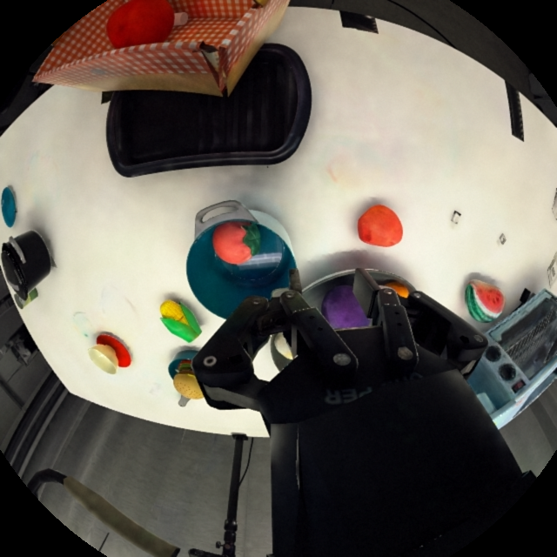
Taking depth into account, the toy corn cob near <188, 327> and the red plate near <119, 347> are 23.4 centimetres apart.
Measured from the camera, the toy corn cob near <188, 327> is 31.1 centimetres away.
The distance between the camera and the light red toy food near <385, 225> comes out to 22.6 centimetres.
Measured in 3D, the distance from the toy watermelon slice near <479, 300> to the light red toy food near <385, 225> is 25.4 centimetres.
Compared with the toy watermelon slice near <479, 300>, the red plate near <119, 347> is farther from the lens by 10.8 centimetres.
The spot at <312, 332> is at a depth of 8.7 centimetres.
The z-distance from the camera to the spot at <161, 231> is 27.9 centimetres.
For the spot at <169, 414> versus the spot at <237, 117>, the deeper object is the spot at <169, 414>.
